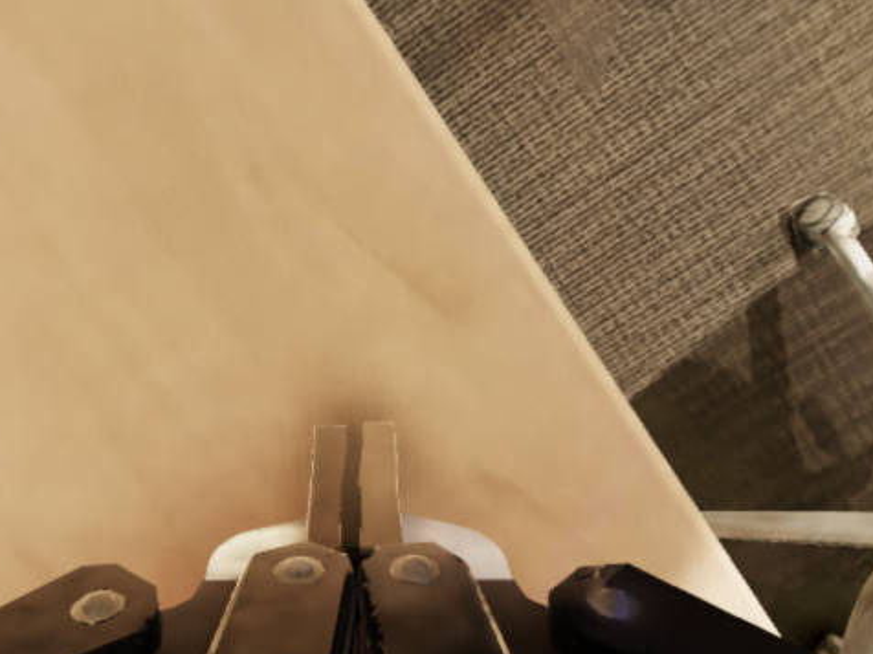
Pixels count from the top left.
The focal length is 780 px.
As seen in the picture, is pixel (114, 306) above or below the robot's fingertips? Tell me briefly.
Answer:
In the picture, pixel (114, 306) is above the robot's fingertips.
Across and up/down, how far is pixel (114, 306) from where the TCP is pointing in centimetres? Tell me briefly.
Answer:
Just 4.0 cm to the left and 2.7 cm up.
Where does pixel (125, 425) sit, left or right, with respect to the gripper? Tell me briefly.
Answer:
Pretty sure it's left.
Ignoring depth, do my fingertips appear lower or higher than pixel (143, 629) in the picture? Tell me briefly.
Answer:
In the picture, the fingertips appear higher than pixel (143, 629).
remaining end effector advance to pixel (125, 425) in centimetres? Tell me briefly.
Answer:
Estimated 0.8 cm.
